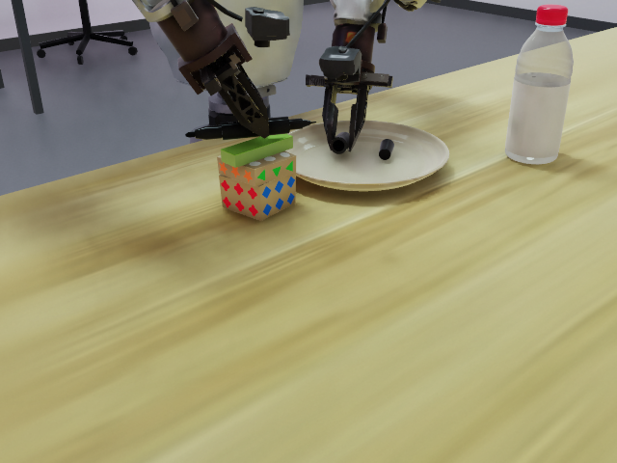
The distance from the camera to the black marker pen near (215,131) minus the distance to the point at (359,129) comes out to -141 millimeters.
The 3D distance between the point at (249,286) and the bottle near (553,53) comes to 418 millimeters.
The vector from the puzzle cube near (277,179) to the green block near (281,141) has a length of 38 millimeters.
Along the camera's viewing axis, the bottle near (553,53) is 727 millimeters out.
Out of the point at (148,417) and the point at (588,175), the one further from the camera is the point at (588,175).
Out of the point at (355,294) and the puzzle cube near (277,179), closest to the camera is the point at (355,294).
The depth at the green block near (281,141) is 670 millimeters.
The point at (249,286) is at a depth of 561 millimeters.
